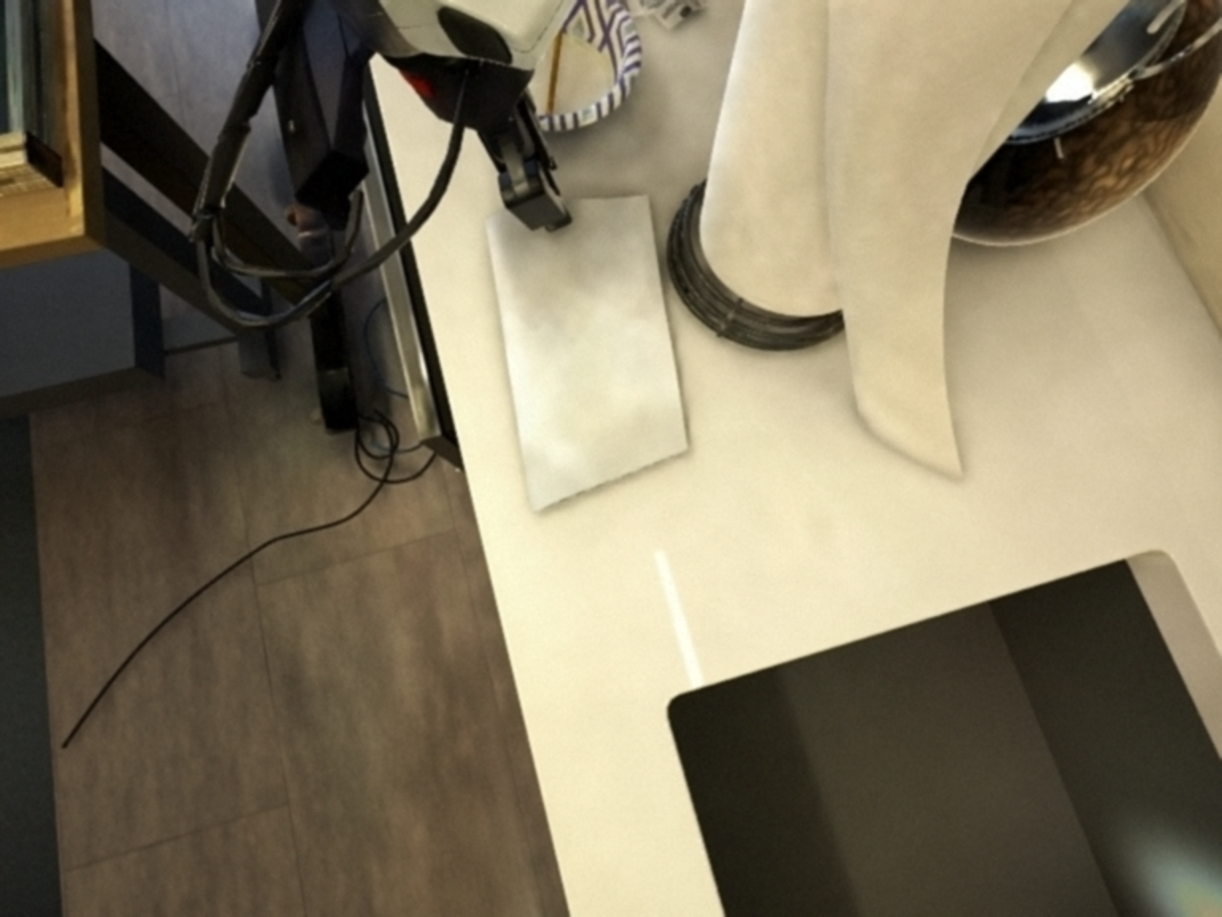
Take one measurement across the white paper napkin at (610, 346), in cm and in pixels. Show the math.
Actual size ≈ 12.7 cm
Opposite edges: (507, 363), (669, 337)
Size in pixels = √((669 - 507)² + (363 - 337)²) = 164 px
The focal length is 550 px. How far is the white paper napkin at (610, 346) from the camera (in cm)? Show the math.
Distance = focal length · actual size / size in pixels = 550 · 12.7 / 164 = 42.6 cm
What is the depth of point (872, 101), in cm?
20.3
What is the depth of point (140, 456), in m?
1.30
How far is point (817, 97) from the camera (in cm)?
23.4
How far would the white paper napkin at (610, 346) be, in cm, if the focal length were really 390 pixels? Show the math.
Distance = focal length · actual size / size in pixels = 390 · 12.7 / 164 = 30.2 cm
